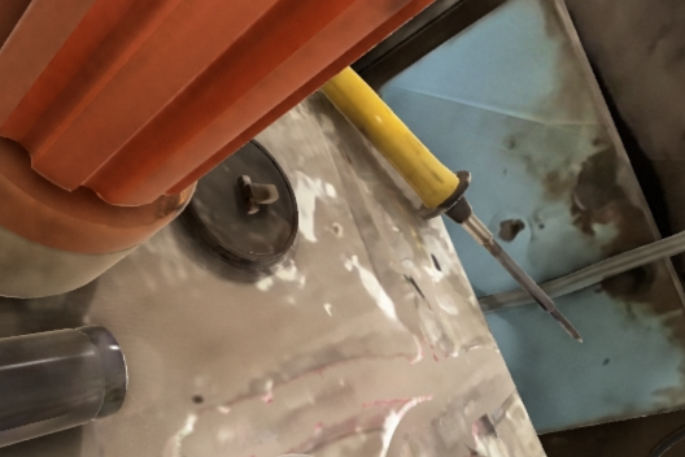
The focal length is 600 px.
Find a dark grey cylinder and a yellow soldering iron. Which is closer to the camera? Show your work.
Dark grey cylinder: pixel (13, 408), depth ≈ 12.1 cm
Yellow soldering iron: pixel (443, 199), depth ≈ 30.1 cm
Compare the depths: 12.1 < 30.1
Closer to the camera: dark grey cylinder
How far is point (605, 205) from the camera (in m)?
0.389
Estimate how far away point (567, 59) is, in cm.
39.0
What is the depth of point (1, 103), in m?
0.104
